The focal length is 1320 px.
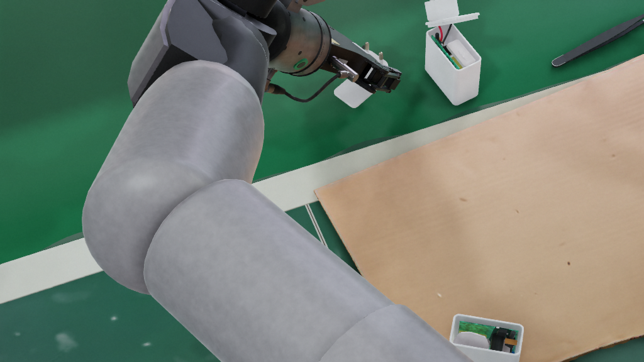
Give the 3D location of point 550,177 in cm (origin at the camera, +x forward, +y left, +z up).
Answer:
(124.8, -21.6, 0.3)

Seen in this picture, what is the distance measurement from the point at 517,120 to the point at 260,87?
0.437 meters

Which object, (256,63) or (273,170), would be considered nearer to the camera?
(256,63)

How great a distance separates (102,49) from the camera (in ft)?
4.501

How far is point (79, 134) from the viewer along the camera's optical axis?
4.301 feet

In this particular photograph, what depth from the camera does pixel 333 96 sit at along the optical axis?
1.325m

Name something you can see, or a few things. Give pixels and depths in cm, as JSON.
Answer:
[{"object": "dark grey tweezers", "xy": [609, 34], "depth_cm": 134.4}]

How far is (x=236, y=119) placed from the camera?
2.620 ft

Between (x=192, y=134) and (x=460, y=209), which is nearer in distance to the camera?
(x=192, y=134)

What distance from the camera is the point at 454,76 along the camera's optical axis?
127.4 centimetres

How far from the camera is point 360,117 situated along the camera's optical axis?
4.292 ft

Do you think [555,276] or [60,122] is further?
[60,122]

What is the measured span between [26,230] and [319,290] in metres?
0.645

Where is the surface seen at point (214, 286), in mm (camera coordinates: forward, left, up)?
(684, 56, -55)

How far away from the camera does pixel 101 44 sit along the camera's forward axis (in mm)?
1376

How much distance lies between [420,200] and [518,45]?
0.222 meters

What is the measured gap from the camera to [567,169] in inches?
49.29

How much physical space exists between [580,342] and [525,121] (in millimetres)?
243
